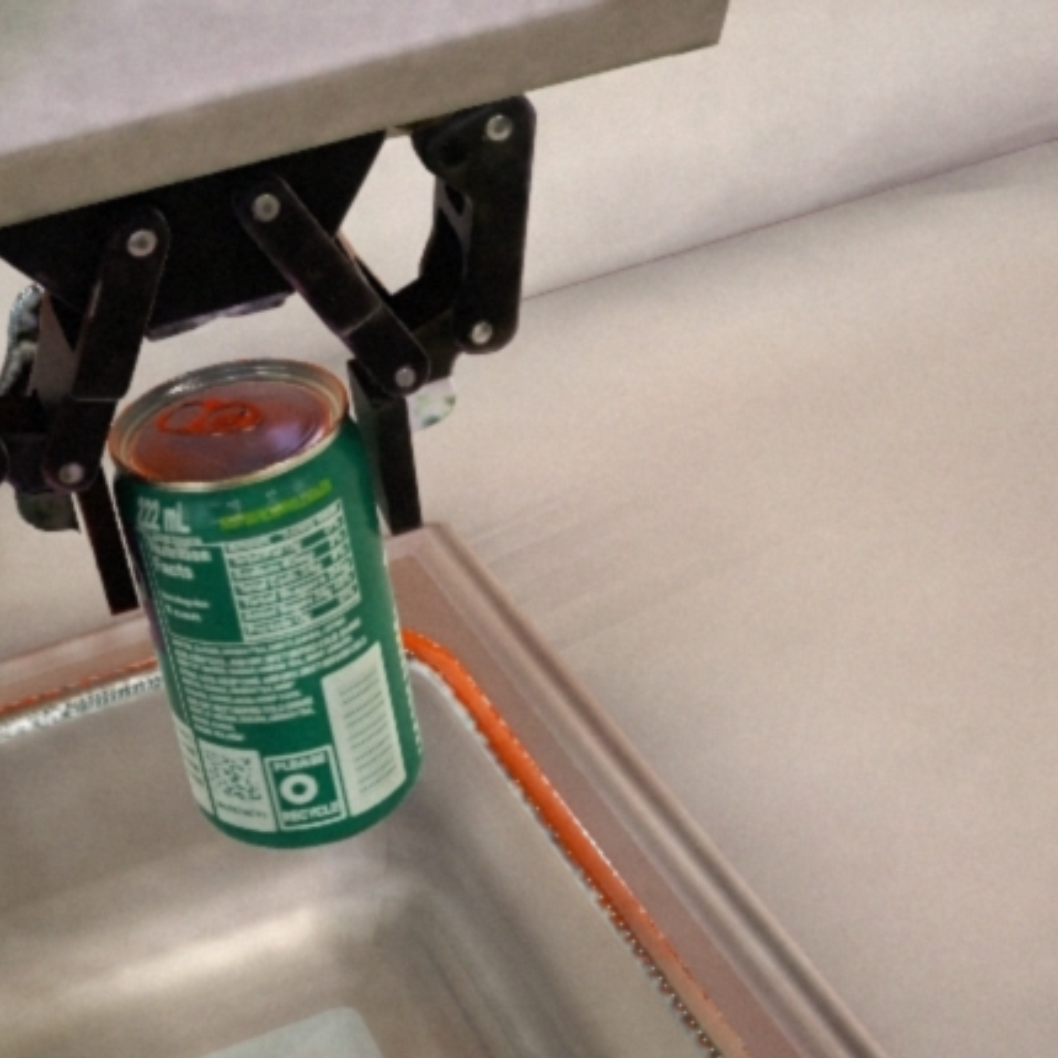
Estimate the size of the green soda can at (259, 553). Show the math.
Real size ≈ 11.3 cm
Edges: (212, 364), (332, 843)
Apparent size = √((332 − 212)² + (843 − 364)²) = 494 px
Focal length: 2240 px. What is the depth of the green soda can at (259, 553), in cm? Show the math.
Depth = focal length × real size / apparent size = 2240 × 11.3 / 494 = 51.2 cm
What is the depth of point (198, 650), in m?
0.493
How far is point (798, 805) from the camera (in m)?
0.581
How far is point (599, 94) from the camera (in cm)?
80.6
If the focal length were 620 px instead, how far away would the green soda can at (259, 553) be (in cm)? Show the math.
Depth = focal length × real size / apparent size = 620 × 11.3 / 494 = 14.2 cm
